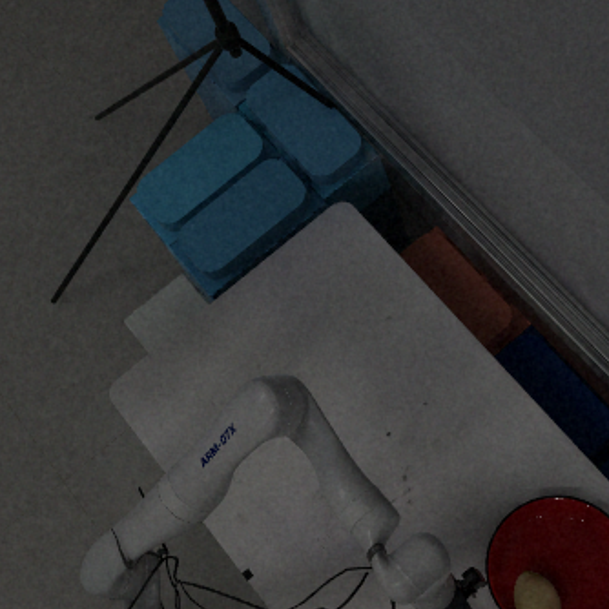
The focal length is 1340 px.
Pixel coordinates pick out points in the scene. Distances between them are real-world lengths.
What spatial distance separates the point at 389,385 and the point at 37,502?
3.458 feet

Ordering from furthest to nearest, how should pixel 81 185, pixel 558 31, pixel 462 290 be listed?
pixel 81 185 > pixel 462 290 > pixel 558 31

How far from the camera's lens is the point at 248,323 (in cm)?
254.7

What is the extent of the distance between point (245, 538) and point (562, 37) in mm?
1139

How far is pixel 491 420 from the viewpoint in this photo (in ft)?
7.80

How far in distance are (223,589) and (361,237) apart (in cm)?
88.2

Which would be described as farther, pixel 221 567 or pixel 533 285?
pixel 221 567

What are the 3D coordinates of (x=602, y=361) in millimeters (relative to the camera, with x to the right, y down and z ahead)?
(540, 104, 2413)

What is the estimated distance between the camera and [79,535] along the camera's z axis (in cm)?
304.3

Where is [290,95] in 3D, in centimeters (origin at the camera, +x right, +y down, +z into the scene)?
(-2.8, -42.8, 276.3)

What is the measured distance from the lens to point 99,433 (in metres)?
3.12

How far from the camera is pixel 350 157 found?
268.1cm

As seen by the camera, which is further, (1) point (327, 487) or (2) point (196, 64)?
(2) point (196, 64)

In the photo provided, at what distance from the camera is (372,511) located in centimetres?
184.5

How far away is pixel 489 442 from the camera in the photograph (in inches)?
93.04

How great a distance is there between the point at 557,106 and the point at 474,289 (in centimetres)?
88.4

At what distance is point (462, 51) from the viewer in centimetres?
202.7
